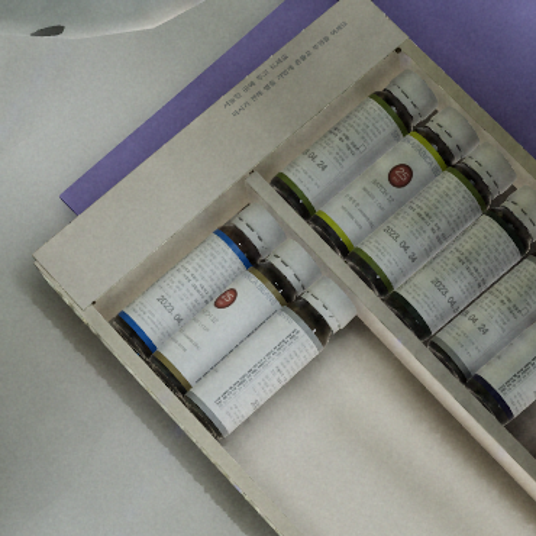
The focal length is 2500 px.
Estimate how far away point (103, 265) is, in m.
1.037
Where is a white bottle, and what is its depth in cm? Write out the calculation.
Pixel: (187, 346)
Edges: (205, 307), (238, 344)
Span in pixels = √((238 − 205)² + (344 − 307)²) = 50 px
Physical span ≈ 2.1 cm
Depth = focal length × physical span / span in pixels = 2500 × 2.1 / 50 = 105.0 cm
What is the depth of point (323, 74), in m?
1.063
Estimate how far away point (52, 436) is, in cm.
104.0
